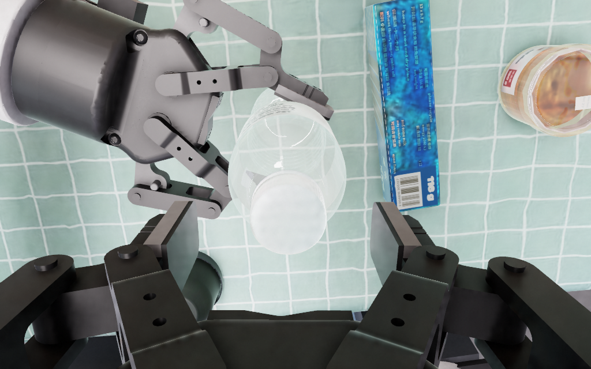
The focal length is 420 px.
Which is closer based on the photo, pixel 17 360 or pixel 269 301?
pixel 17 360

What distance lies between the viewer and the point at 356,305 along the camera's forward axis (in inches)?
21.12

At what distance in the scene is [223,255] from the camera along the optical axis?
0.511m

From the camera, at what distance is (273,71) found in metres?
0.244

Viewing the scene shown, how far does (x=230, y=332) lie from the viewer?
0.276ft

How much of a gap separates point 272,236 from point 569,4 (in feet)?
1.429

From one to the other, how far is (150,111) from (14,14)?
0.079 m

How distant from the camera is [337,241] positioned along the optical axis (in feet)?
1.664

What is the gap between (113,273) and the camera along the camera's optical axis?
102mm

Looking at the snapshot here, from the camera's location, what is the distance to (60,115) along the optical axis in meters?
0.231

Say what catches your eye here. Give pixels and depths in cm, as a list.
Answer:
- clear round tub [510,101]: 42.8 cm
- blue box [391,59]: 39.1 cm

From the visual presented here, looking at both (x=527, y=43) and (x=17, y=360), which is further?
(x=527, y=43)

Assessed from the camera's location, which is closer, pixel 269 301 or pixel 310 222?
pixel 310 222

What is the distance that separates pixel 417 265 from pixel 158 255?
0.071 meters

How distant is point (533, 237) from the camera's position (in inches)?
20.15

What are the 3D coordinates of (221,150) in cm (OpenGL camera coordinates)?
(-8.2, 3.8, -46.9)

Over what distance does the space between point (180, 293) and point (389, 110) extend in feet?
1.159

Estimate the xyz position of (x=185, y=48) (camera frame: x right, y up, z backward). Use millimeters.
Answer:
(-62, 77, -241)
